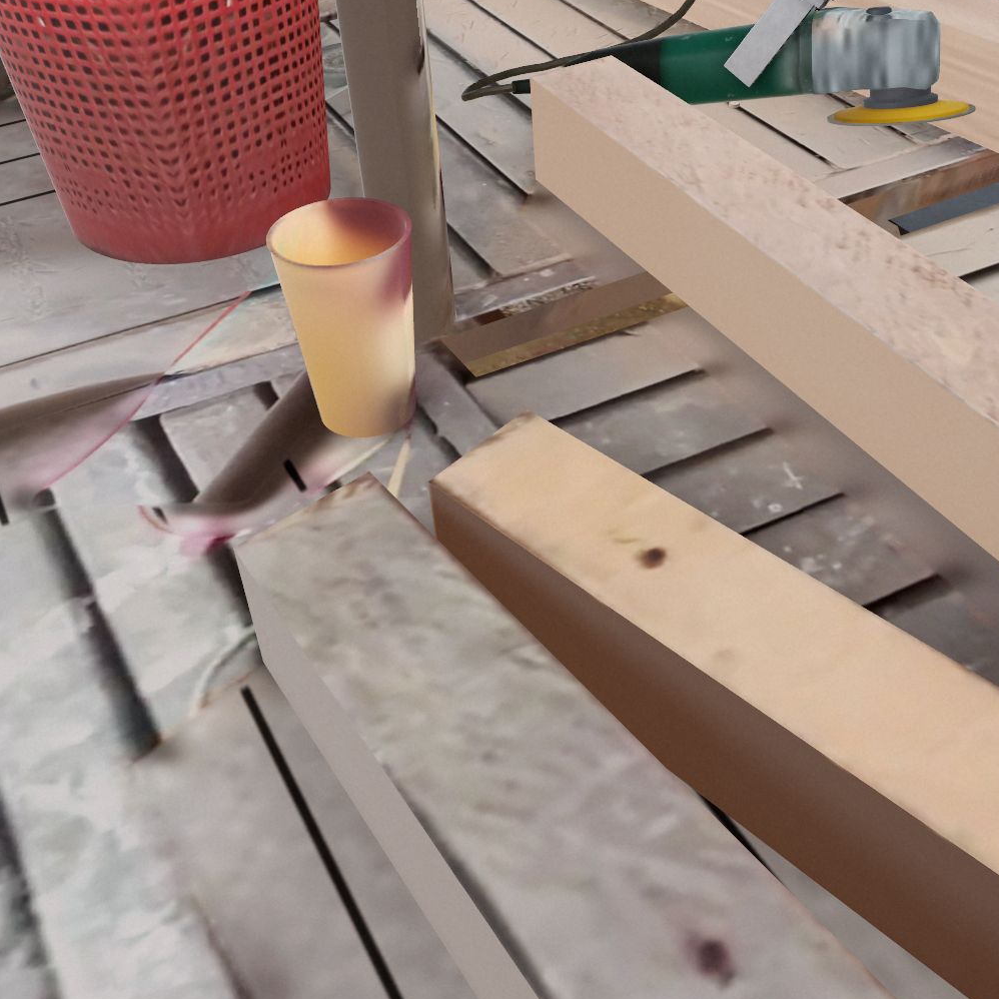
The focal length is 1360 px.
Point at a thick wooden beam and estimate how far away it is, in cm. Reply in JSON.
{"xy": [678, 191], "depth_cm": 85.2}
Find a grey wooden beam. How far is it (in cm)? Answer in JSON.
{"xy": [567, 918], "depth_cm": 45.9}
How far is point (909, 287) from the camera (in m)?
0.75
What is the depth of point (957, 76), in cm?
103.3
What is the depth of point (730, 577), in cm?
58.0
